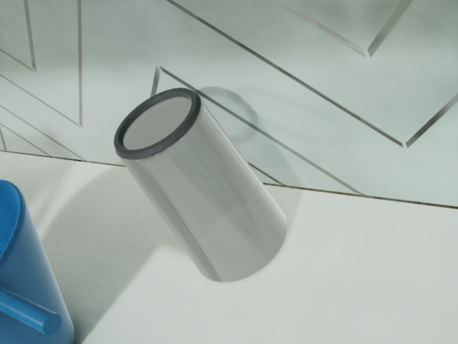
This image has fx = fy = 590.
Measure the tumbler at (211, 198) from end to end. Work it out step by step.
Physical size ≈ 12.3 cm
Edges: (142, 102), (261, 269)
Size in the image = √((261 - 142)² + (269 - 102)²) = 205 px
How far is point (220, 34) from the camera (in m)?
0.322
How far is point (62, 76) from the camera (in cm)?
45.8
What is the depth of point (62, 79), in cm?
46.2
